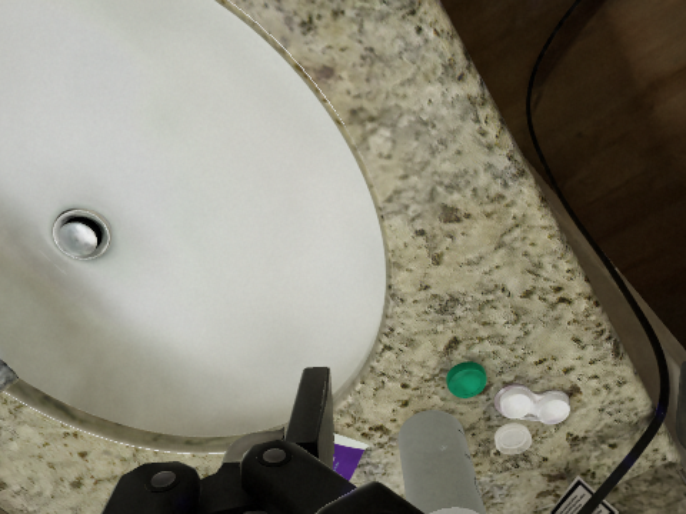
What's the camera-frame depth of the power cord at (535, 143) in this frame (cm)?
around 103.2 cm
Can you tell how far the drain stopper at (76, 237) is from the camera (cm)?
around 60.1 cm
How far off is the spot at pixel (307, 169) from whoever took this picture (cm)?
around 51.5 cm
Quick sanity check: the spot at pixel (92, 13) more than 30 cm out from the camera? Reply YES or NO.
YES
